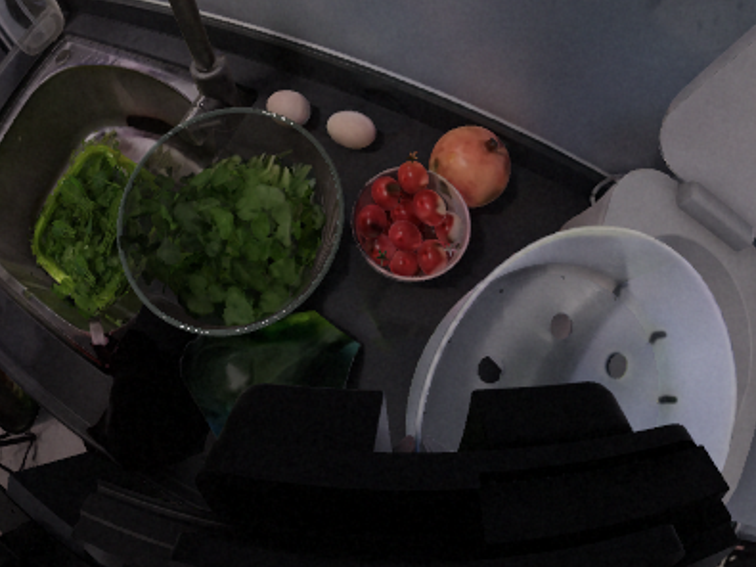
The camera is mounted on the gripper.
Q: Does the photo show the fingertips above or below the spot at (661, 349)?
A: below
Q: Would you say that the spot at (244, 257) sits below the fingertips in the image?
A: no
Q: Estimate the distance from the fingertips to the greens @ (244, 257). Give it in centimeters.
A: 23.5 cm
